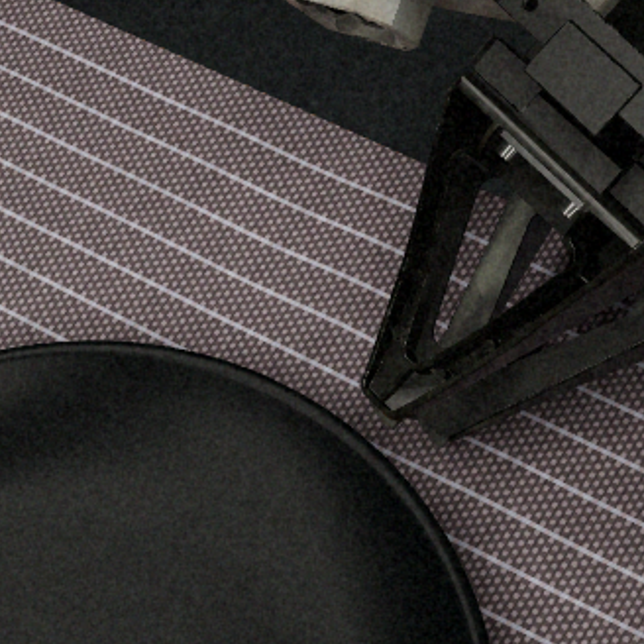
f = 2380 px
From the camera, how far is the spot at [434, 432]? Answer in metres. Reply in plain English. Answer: About 0.585 m from the camera.
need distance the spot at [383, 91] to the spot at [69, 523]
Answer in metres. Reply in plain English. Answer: approx 0.875 m
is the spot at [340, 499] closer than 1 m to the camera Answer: Yes
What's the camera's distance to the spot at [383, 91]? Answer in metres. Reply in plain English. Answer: Looks like 1.436 m.
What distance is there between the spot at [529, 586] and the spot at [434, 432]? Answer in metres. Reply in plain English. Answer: Around 0.044 m.
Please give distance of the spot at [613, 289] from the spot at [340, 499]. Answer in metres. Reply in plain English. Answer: The distance is about 0.090 m.
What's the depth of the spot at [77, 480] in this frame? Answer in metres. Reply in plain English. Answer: The camera is 0.592 m from the spot at [77, 480].
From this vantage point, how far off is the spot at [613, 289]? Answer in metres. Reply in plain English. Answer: I'd estimate 0.527 m.
